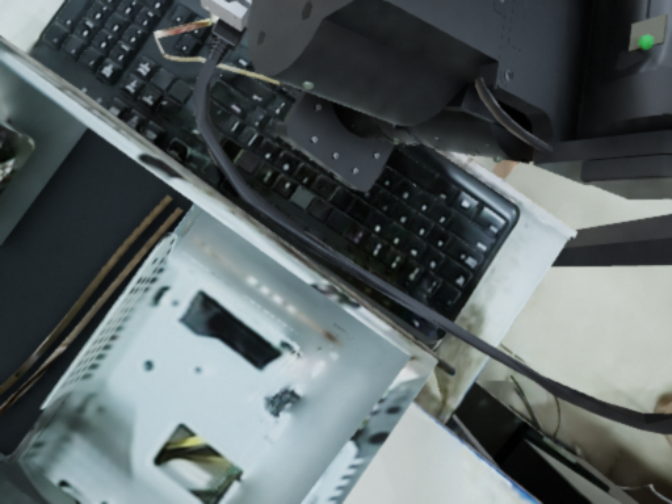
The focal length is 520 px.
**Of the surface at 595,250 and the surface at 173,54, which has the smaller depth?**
The surface at 173,54.

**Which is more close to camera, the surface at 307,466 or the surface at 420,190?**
The surface at 307,466.

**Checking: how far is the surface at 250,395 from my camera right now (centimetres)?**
25.5 centimetres.

